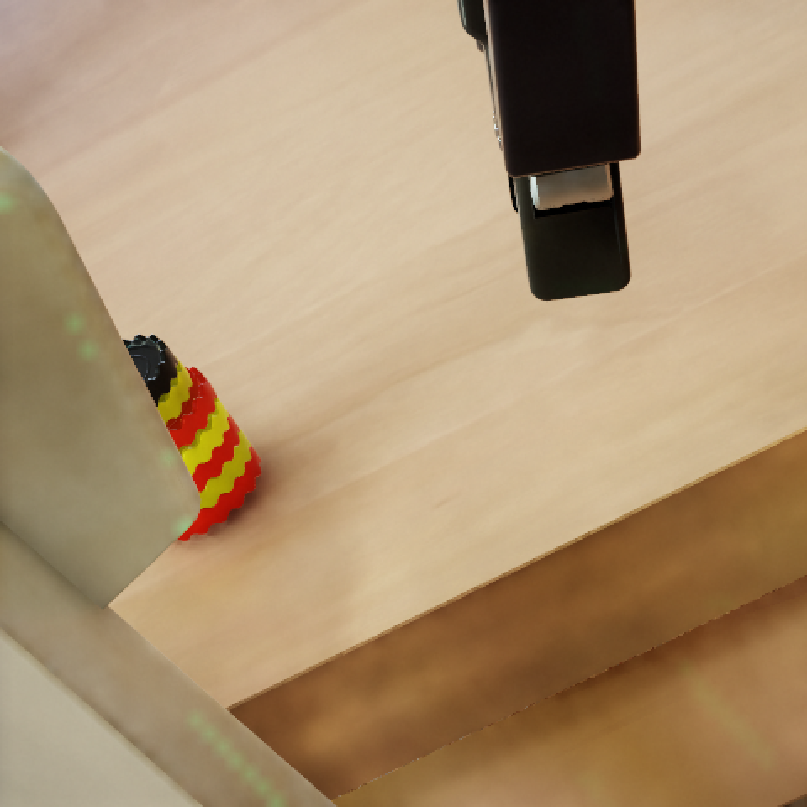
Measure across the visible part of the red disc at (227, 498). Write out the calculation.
Actual size ≈ 2.5 cm
Opposite edges: (200, 534), (260, 457)
Size in the image = √((260 − 200)² + (534 − 457)²) = 98 px
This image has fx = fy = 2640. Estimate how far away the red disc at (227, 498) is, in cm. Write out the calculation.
Depth = focal length × actual size ÷ size in the image = 2640 × 2.5 ÷ 98 = 67.3 cm
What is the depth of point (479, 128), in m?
0.724
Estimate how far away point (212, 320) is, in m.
0.718
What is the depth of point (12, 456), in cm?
45.2
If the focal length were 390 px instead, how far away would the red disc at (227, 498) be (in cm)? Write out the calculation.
Depth = focal length × actual size ÷ size in the image = 390 × 2.5 ÷ 98 = 9.9 cm
